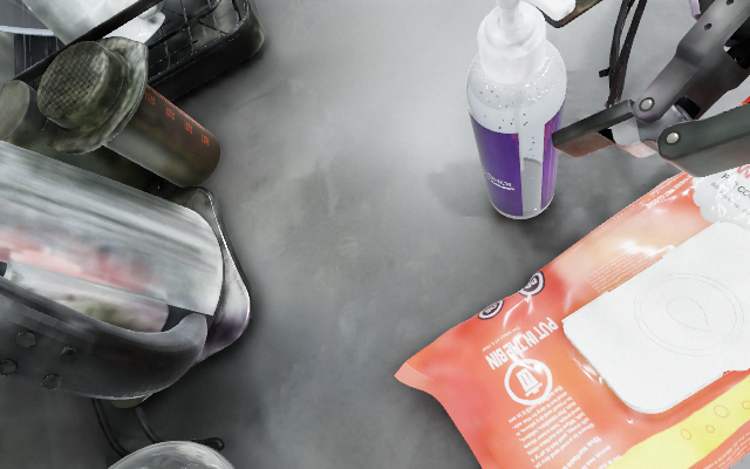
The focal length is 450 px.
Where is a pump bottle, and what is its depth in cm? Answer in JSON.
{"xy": [500, 104], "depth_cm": 20.4}
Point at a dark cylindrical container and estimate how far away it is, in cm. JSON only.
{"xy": [141, 114], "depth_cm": 36.0}
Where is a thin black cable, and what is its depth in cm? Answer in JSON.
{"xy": [110, 435], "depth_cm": 38.8}
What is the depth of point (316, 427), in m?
0.339
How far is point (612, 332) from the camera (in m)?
0.245
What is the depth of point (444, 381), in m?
0.285
